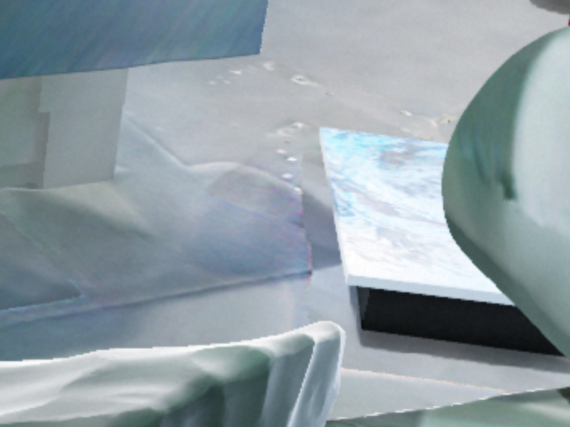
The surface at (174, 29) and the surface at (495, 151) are 24.6 cm apart.
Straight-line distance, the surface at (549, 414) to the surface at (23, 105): 50.0 cm.
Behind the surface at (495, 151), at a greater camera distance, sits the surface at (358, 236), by 26.5 cm.
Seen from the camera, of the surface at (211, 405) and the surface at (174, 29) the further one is the surface at (174, 29).
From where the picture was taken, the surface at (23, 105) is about 120.1 cm away.
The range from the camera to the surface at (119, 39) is 101.3 cm.
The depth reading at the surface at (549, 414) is 85.4 cm.
